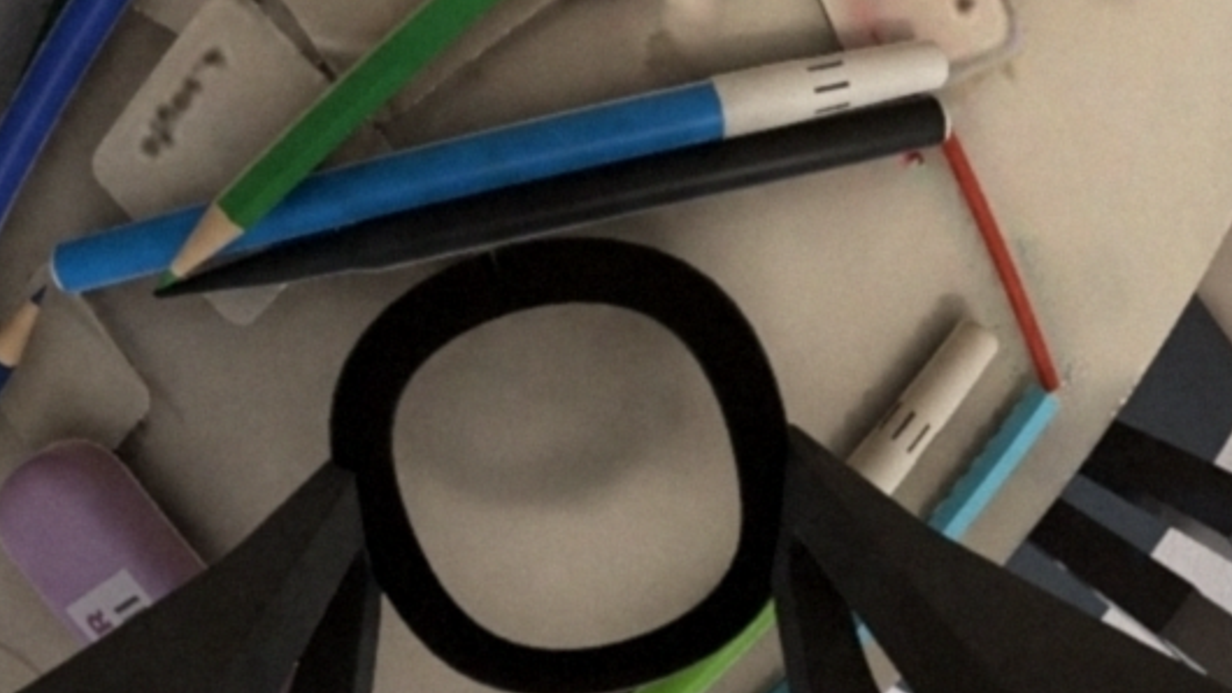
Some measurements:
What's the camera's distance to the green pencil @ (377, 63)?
About 11.7cm
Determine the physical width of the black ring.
About 5.3cm
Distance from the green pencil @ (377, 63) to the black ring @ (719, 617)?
About 9.2cm
